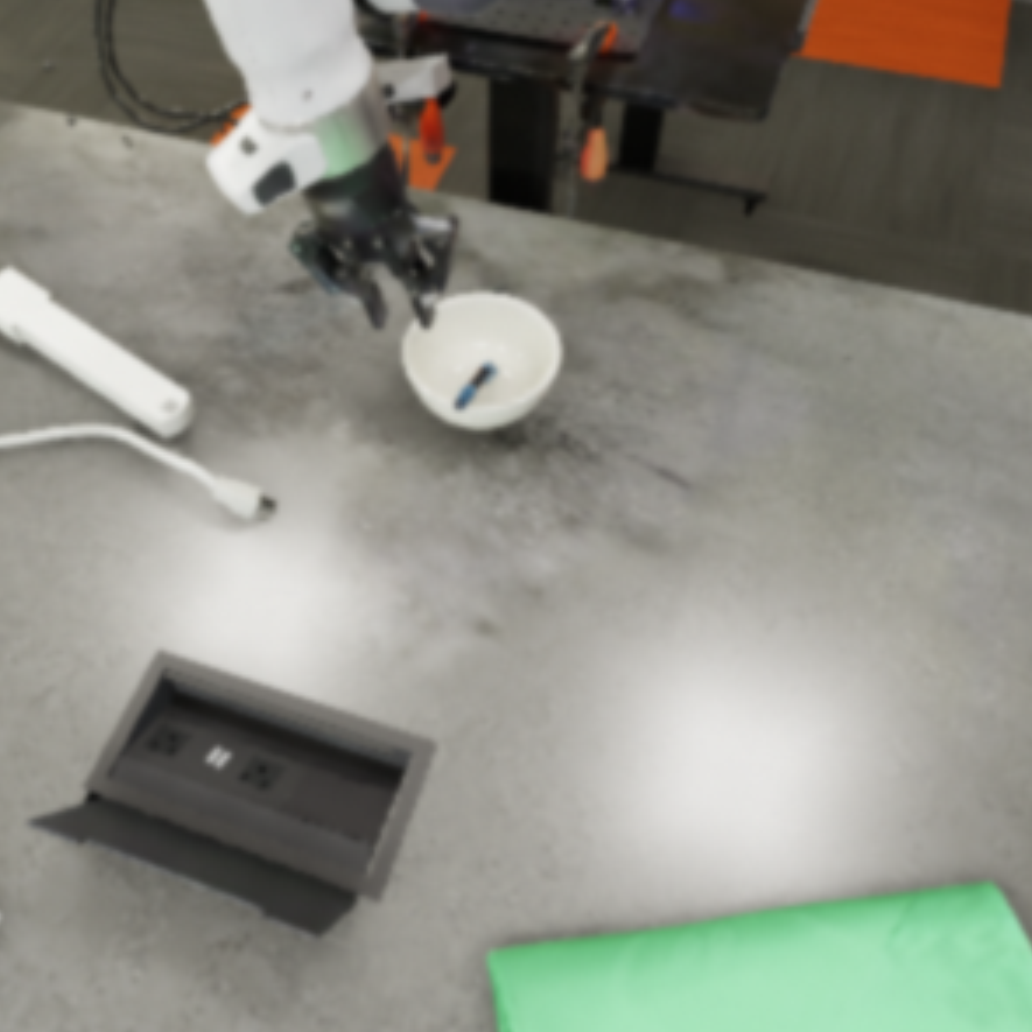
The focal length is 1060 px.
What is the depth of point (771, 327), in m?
0.961
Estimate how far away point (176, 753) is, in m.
0.781
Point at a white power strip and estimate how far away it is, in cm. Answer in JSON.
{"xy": [99, 362], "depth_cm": 94.9}
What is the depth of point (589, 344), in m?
0.963
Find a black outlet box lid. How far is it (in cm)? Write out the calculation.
Pixel: (85, 823)
Edges: (61, 811), (338, 917)
Size in pixels = √((338 - 61)² + (917 - 811)²) = 297 px
True size ≈ 19.8 cm
Distance from the camera = focal length × true size / size in pixels = 1060 × 19.8 / 297 = 70.7 cm
